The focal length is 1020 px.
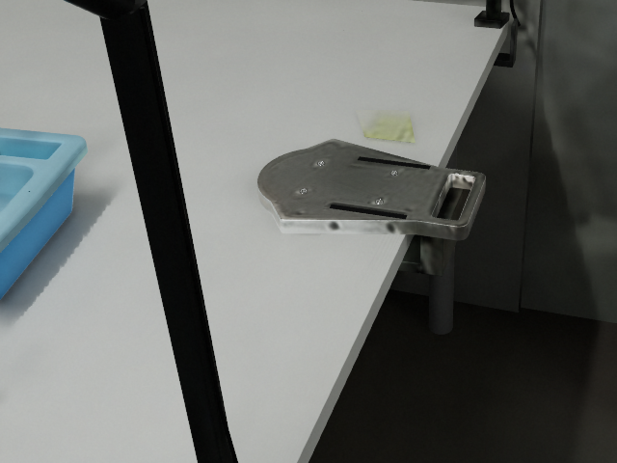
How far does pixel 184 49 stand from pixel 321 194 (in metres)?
0.532

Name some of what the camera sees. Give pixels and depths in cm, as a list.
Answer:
- sticky note (391, 122): 142.5 cm
- grey metal plate (395, 195): 124.4 cm

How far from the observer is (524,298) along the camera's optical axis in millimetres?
2080

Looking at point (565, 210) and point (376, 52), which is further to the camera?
point (565, 210)

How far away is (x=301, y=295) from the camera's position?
1.129m

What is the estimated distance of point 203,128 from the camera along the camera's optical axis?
145.1 centimetres

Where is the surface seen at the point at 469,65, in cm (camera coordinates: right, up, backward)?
(24.5, 25.4, -156.1)

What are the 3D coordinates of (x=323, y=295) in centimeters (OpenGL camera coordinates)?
(1.6, -7.1, -112.7)

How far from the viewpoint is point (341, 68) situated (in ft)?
5.175

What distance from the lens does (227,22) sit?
1.749 m

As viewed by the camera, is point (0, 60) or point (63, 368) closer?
point (63, 368)

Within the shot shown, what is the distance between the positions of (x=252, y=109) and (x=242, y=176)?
0.181 meters

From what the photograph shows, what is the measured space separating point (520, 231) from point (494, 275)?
0.409 ft

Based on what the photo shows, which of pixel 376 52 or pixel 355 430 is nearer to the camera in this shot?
pixel 376 52

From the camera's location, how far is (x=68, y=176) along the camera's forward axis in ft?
4.090

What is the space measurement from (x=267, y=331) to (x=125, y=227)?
0.910ft

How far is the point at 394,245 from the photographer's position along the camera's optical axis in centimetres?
119.4

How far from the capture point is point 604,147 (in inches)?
71.96
